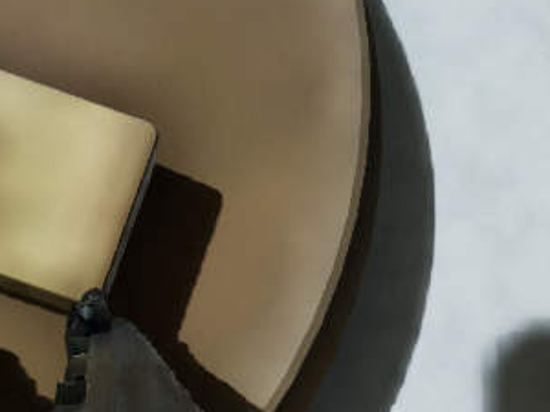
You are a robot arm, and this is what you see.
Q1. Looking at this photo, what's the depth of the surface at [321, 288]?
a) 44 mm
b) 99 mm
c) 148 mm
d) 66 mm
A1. b)

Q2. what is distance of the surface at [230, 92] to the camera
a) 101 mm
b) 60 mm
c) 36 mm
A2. a)

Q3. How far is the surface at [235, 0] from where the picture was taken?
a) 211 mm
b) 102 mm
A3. b)

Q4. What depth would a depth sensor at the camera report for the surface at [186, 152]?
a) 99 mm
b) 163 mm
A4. a)

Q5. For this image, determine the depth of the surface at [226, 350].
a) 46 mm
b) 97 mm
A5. b)

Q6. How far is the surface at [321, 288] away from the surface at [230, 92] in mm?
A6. 19 mm

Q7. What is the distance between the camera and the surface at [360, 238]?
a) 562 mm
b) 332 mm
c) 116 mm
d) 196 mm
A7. c)

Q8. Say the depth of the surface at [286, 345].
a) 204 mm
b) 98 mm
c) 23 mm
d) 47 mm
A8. b)

